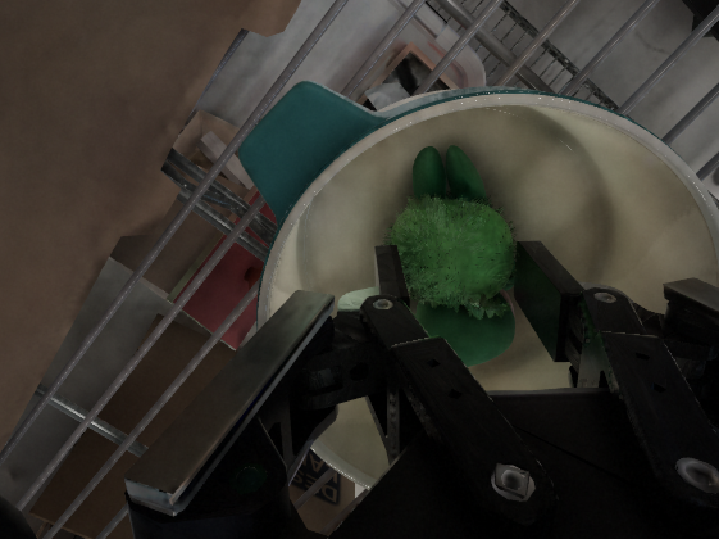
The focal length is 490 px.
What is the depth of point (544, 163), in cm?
17.6
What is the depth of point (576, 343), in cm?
12.9
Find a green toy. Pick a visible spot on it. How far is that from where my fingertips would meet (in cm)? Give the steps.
Where the fingertips would meet: pixel (455, 268), depth ≈ 17.0 cm
Green toy: pixel (451, 243), depth ≈ 15.7 cm
Ahead = object depth - fingertip depth = 15.7 - 17.0 = -1.3 cm
Right of the fingertips ≈ -0.4 cm
Down from the fingertips ≈ -1.0 cm
Total distance = √(ahead² + right² + down²) = √((-1.3)² + (-0.4)² + (-1.0)²) = 1.7 cm
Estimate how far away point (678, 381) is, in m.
0.09
